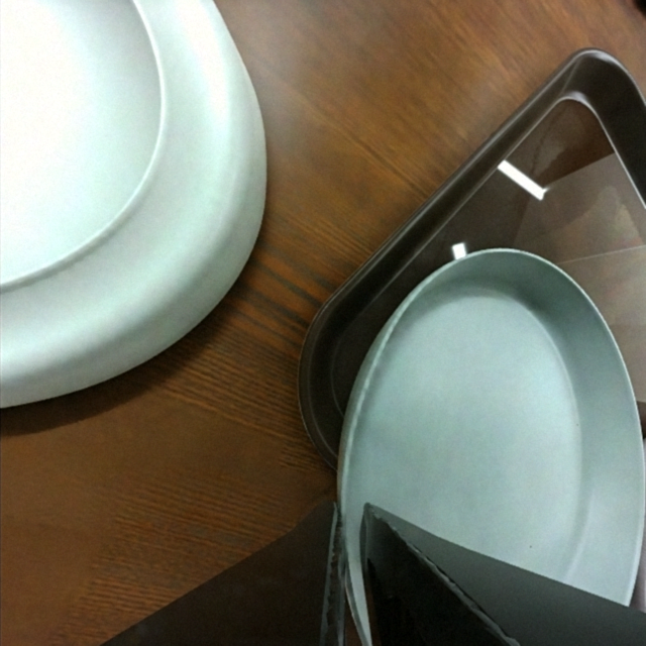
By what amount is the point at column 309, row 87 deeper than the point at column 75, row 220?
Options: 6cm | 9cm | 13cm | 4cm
4cm
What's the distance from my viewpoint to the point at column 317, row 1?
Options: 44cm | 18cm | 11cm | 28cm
11cm
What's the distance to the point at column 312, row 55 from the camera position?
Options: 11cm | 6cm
11cm
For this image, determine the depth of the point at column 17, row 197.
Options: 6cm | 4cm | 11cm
6cm
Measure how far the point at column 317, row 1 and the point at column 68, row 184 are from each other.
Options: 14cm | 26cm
14cm
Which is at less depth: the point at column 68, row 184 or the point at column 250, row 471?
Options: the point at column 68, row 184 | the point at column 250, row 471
the point at column 68, row 184
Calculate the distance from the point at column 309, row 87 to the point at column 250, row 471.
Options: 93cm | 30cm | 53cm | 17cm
17cm
